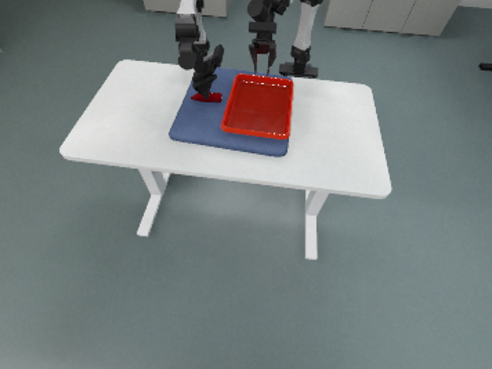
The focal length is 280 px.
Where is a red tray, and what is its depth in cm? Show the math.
Location: (242, 112)
Edges: (226, 101), (292, 110)
Apparent span = sqrt((292 - 226)**2 + (110 - 101)**2) = 67 px
Actual span ~ 26.2 cm
Depth = focal length * actual span / apparent span = 280 * 26.2 / 67 = 109.5 cm
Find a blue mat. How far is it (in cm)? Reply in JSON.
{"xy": [195, 125], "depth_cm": 106.3}
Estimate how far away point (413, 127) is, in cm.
217.3
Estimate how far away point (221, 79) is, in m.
1.23
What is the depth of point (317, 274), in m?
1.50
